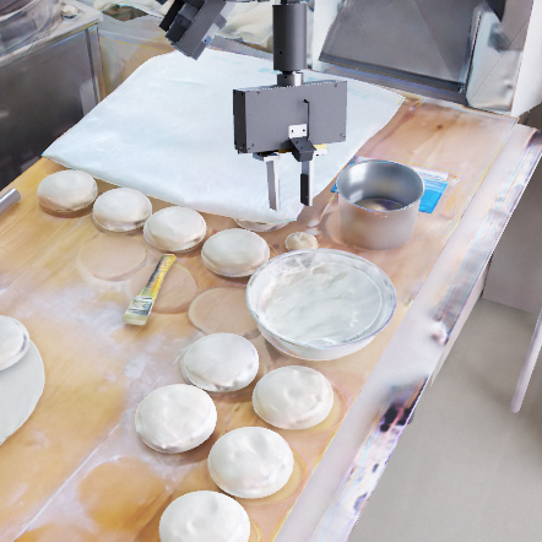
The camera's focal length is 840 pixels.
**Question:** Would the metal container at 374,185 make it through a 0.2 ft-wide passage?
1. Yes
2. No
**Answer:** 2.

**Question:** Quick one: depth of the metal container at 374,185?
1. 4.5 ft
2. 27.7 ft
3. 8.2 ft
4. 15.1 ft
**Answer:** 1.

